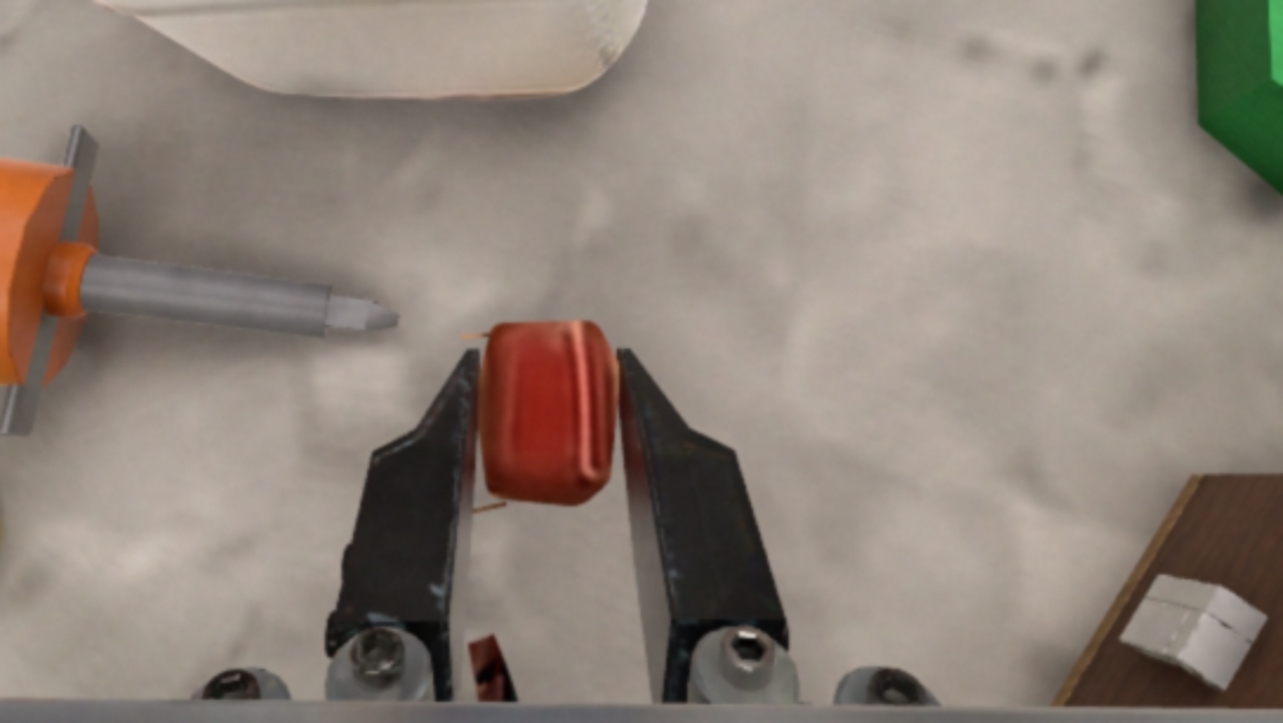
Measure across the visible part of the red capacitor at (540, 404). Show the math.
Physical size ≈ 2.9 cm
Edges: (540, 320), (540, 503)
Apparent size = 503 - 320 = 183 px
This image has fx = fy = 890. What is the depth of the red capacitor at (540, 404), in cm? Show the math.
Distance from the camera = focal length × physical size / apparent size = 890 × 2.9 / 183 = 14.1 cm
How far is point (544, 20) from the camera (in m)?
0.16
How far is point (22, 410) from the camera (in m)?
0.18
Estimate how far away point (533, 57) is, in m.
0.18
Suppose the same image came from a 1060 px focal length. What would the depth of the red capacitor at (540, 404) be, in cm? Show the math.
Distance from the camera = focal length × physical size / apparent size = 1060 × 2.9 / 183 = 16.8 cm
